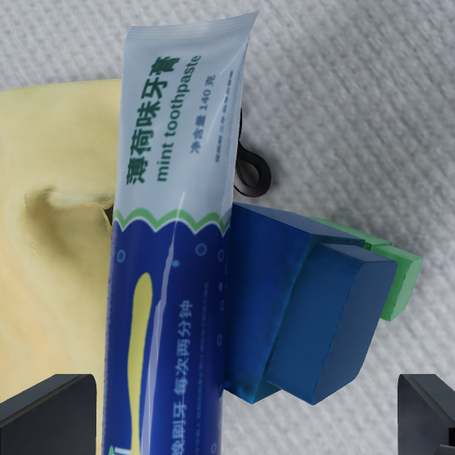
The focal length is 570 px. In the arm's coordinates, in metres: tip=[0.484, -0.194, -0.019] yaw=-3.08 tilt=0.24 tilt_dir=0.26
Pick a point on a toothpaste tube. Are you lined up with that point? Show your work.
Toothpaste tube: at (193, 103)
Going straight down, the gripper lands at: (319, 344)
Error right in the image ~ -0.037 m
Error up in the image ~ 0.078 m
Image right, in the arm's axes = (cos(yaw), sin(yaw)) = (cos(-3.08), sin(-3.08)) = (-0.998, -0.062)
Image up, in the arm's axes = (-sin(yaw), cos(yaw)) = (0.062, -0.998)
Move = error right * image right + error up * image up = -0.037 * (-0.998, -0.062) + 0.078 * (0.062, -0.998) = (0.042, -0.076) m
Target = tip + move = (0.484, -0.194) + (0.042, -0.076) = (0.526, -0.270) m
Length of the move = sqrt(0.042**2 + (-0.076)**2) = 0.087 m
Lined up (within 0.02 m)? 0.087 >= 0.02, so no
